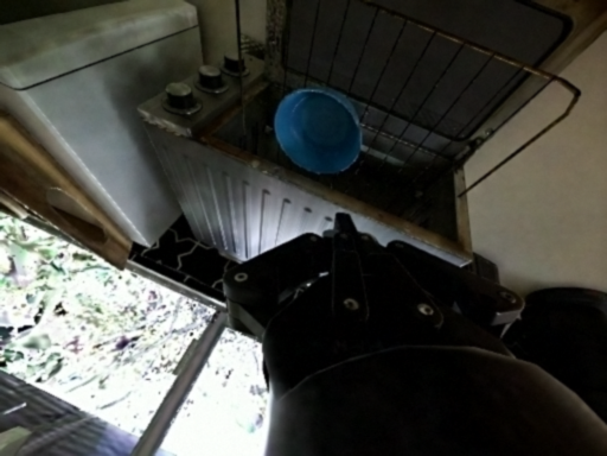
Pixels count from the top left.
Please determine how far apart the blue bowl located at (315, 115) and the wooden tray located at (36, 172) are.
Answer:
372 mm
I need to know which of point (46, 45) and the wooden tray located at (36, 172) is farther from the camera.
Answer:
the wooden tray located at (36, 172)
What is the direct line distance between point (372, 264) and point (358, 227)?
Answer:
163 mm
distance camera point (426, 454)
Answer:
28 mm
